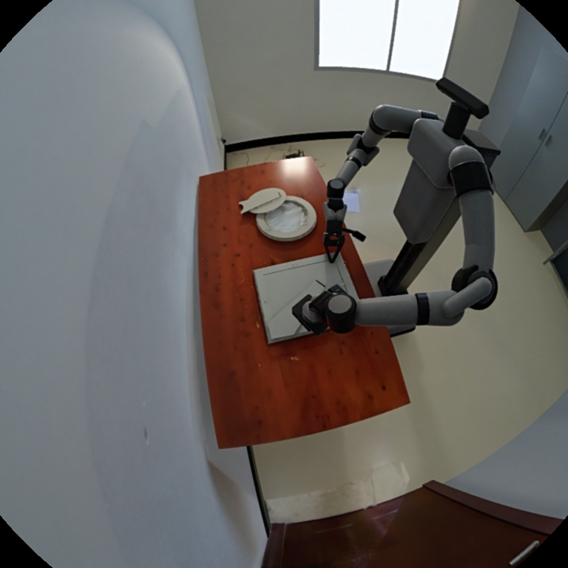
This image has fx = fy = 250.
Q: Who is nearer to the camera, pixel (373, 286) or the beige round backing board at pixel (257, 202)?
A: The beige round backing board at pixel (257, 202).
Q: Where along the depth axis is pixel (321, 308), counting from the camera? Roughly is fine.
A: 52 cm.
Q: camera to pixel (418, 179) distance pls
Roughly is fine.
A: 66 cm.
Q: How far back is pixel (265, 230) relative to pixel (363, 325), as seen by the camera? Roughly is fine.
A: 47 cm.
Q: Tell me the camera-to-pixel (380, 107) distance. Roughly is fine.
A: 59 cm.
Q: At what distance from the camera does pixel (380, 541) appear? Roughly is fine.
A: 61 cm.
